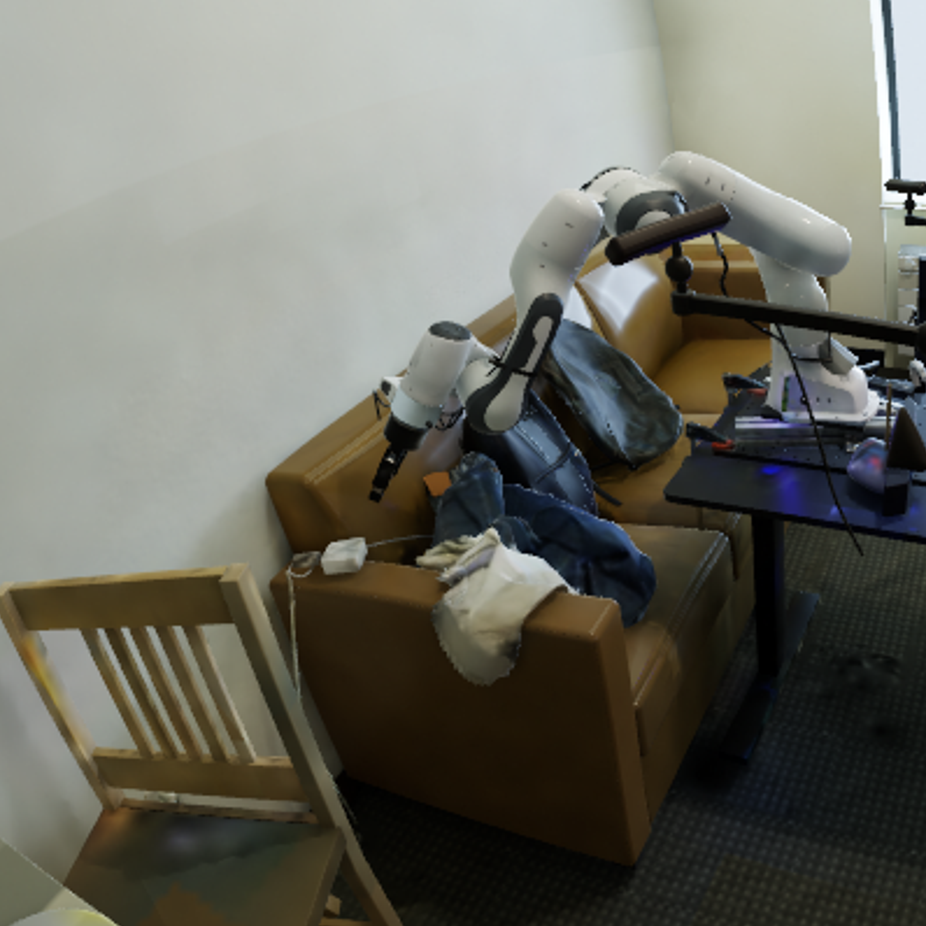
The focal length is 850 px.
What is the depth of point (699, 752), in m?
1.954
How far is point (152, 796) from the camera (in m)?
1.431
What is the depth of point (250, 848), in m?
1.136
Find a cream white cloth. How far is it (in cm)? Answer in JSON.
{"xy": [489, 652], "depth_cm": 135.4}
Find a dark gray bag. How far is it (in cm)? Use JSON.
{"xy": [613, 410], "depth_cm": 220.7}
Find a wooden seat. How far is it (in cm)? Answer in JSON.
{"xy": [196, 871], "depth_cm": 111.0}
